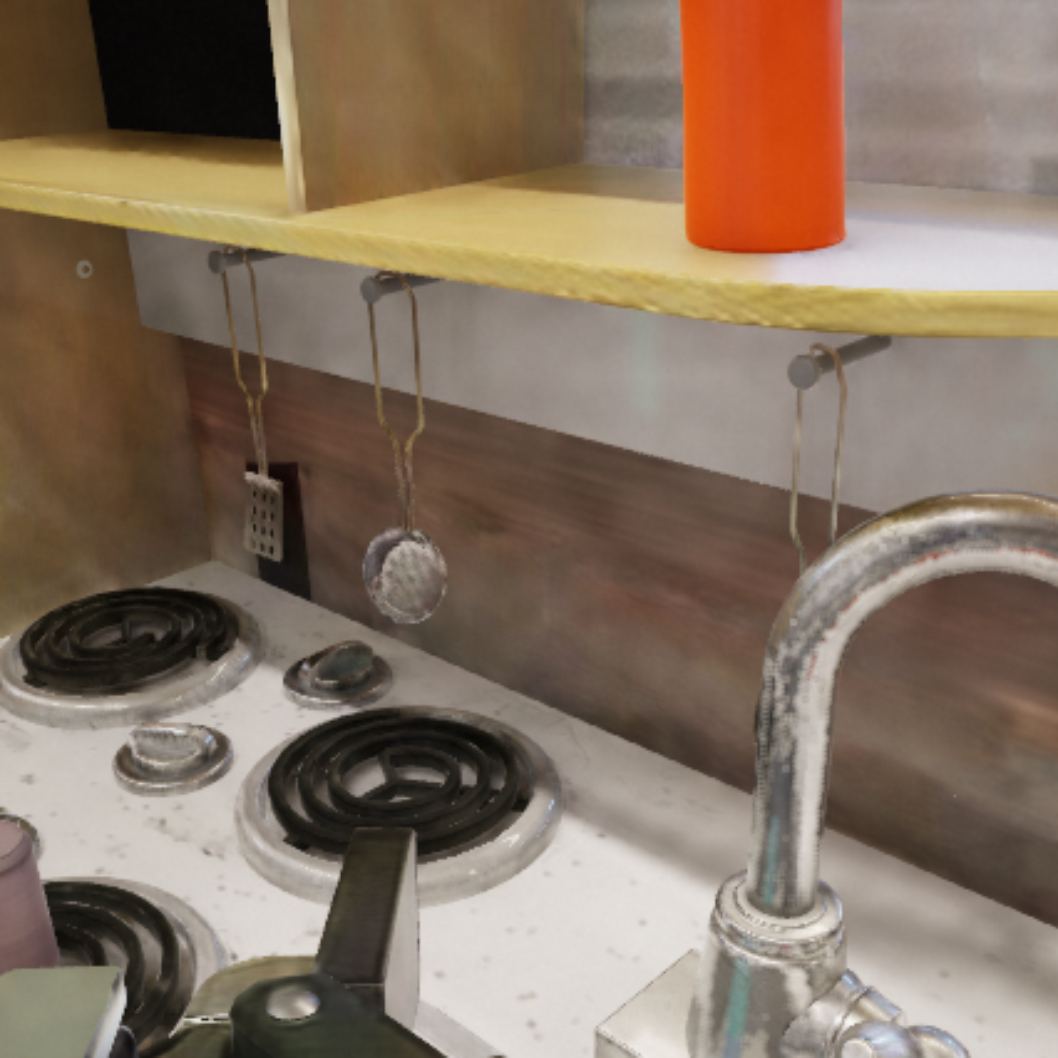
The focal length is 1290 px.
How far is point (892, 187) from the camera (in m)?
0.367
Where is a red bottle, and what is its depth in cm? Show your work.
Location: (761, 3)
Edges: (683, 60), (844, 58)
Apparent span = sqrt((844 - 683)**2 + (60 - 58)**2) = 161 px
Real span ~ 3.4 cm
Depth = focal length * real span / apparent span = 1290 * 3.4 / 161 = 27.2 cm
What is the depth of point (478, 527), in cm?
59.6
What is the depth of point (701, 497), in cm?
49.7
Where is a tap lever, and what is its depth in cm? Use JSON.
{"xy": [915, 1056], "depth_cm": 29.8}
